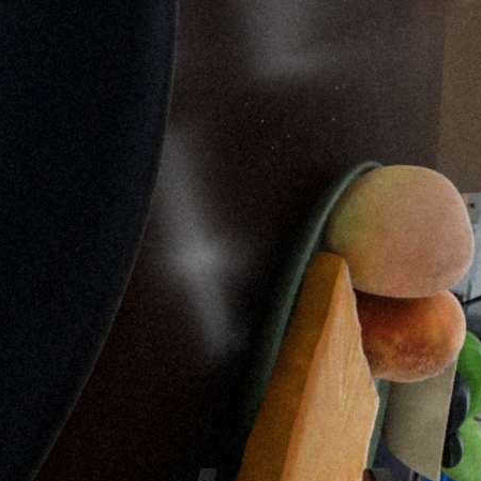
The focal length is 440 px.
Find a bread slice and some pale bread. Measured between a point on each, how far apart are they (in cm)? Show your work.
Bread slice: pixel (309, 403), depth ≈ 14.2 cm
Pale bread: pixel (420, 239), depth ≈ 18.7 cm
Difference across the image ≈ 7.8 cm
Depth difference = 18.7 − 14.2 = 4.5 cm
Straight-line distance = √(difference across the image² + depth difference²) = √(7.8² + 4.5²) = 9.0 cm
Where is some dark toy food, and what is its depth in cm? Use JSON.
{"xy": [450, 445], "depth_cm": 39.1}
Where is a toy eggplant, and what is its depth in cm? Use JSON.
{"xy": [459, 419], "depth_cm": 39.0}
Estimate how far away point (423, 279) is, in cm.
19.5
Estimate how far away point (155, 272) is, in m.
0.116
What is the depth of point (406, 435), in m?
0.417
